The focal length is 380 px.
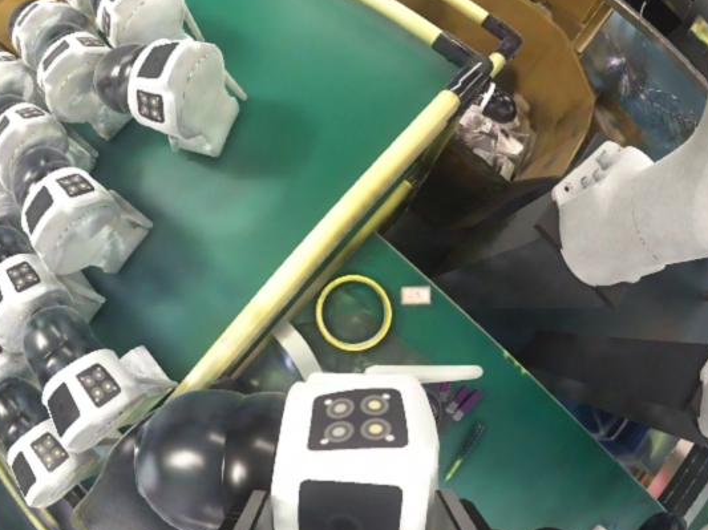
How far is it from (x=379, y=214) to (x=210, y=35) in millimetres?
466

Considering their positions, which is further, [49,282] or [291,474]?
[49,282]

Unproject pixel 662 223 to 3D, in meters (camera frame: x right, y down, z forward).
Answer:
(0.292, -0.036, 0.281)

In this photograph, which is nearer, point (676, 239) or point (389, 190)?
point (676, 239)

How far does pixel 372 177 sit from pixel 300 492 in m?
0.33

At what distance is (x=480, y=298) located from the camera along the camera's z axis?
0.92 m

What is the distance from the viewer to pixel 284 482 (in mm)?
131

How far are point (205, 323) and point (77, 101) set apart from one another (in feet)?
1.03

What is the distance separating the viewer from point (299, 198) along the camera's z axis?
44.0cm

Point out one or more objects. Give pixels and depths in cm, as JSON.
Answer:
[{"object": "yellow tape roll", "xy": [338, 344], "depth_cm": 43.5}]

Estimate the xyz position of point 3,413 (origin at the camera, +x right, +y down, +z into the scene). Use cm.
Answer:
(-37.4, 16.6, 26.9)

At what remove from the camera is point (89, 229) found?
0.32 meters

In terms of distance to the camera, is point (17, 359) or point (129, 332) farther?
point (129, 332)

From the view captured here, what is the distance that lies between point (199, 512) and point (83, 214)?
296 millimetres

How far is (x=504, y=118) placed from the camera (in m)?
0.88

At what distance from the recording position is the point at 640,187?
30.9 cm

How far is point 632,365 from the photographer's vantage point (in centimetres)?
65.6

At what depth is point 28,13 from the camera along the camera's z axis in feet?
0.97
